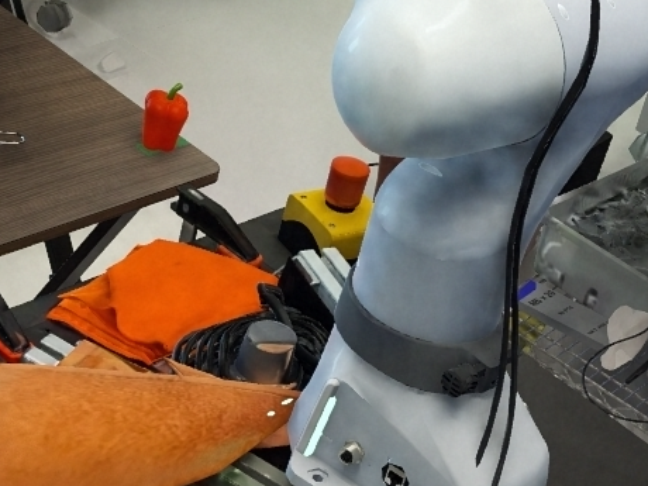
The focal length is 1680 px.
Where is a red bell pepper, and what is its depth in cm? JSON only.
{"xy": [158, 109], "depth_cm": 174.0}
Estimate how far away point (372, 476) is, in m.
1.213
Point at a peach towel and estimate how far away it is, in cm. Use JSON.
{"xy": [95, 459], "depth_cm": 120.7}
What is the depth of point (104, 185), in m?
1.701
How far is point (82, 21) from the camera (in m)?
3.505
